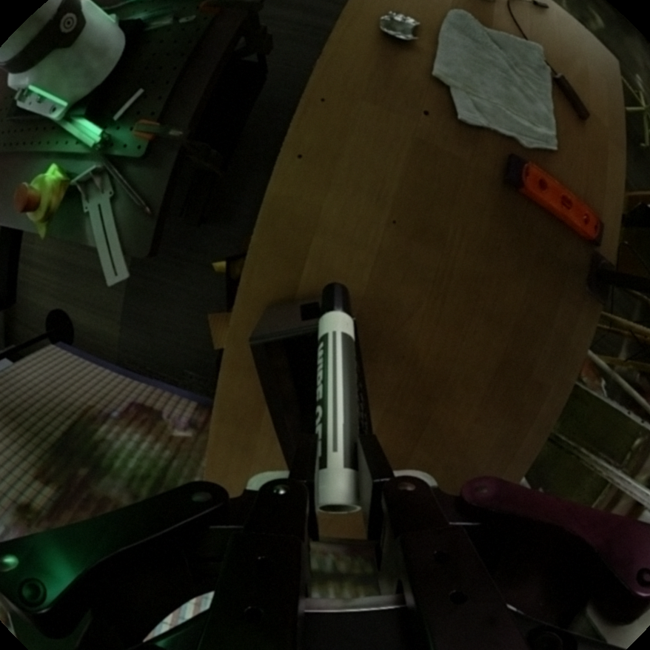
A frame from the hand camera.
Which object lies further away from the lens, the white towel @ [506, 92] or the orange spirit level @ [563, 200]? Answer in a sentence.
Between the white towel @ [506, 92] and the orange spirit level @ [563, 200], the one lying at greater depth is the orange spirit level.

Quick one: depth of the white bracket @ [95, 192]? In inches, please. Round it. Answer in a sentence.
Seen from the camera, the white bracket @ [95, 192] lies at a depth of 12 in.

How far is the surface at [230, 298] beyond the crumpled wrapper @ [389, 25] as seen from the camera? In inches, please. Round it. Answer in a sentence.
The depth offset of the surface at [230, 298] relative to the crumpled wrapper @ [389, 25] is 32 in.

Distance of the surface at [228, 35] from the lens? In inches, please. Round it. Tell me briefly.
The surface at [228, 35] sits 11 in from the camera.

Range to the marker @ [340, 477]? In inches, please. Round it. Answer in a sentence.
In this image, the depth of the marker @ [340, 477] is roughly 4 in.

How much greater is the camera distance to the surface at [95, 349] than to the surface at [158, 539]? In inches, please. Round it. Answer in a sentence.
Compared with the surface at [158, 539], the surface at [95, 349] is farther from the lens by 45 in.

